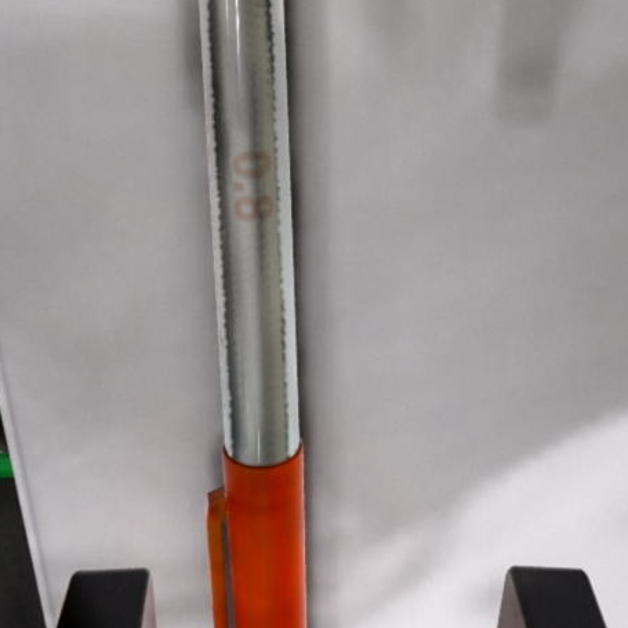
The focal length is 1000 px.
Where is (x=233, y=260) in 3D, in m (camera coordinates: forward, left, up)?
(0.132, 0.011, 0.007)

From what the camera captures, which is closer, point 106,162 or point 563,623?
point 563,623

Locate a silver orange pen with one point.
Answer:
[260,293]

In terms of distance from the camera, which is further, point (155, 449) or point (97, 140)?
point (155, 449)

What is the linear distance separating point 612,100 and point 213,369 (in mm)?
69

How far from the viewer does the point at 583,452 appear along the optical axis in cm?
16.0

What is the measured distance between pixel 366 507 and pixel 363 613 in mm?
25

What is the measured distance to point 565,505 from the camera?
166 millimetres

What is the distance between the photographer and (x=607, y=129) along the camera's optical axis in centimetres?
13.4

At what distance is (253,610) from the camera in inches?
6.32

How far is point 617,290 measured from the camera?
0.146 metres

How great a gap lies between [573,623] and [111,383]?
8.9 centimetres

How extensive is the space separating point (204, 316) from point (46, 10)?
0.048 meters

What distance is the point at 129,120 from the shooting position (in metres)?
0.134

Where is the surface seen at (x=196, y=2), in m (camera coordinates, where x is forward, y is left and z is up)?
(0.126, 0.015, 0.039)

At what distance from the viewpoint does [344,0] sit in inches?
4.97

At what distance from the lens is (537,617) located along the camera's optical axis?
0.278 ft
